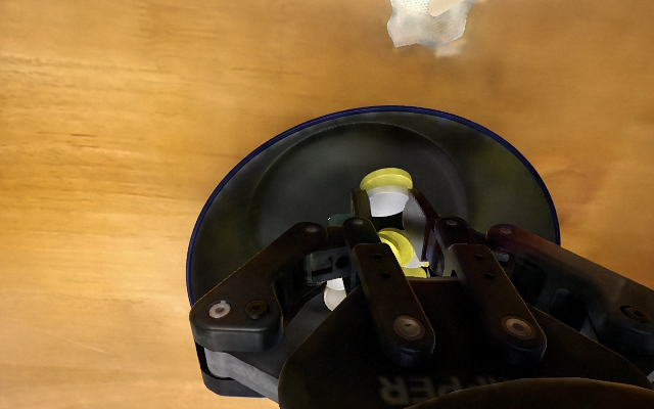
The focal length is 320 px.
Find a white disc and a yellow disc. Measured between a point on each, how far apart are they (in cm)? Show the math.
White disc: at (392, 201), depth: about 16.6 cm
Yellow disc: at (372, 178), depth: about 15.6 cm
Offset across the image: about 1.6 cm
Depth offset = 16.6 - 15.6 = 1.0 cm
Total distance = sqrt(offset across the image^2 + depth offset^2) = sqrt(1.6^2 + 1.0^2) = 1.9 cm
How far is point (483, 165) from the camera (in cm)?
15.7
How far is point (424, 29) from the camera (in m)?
0.161
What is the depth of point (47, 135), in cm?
17.9
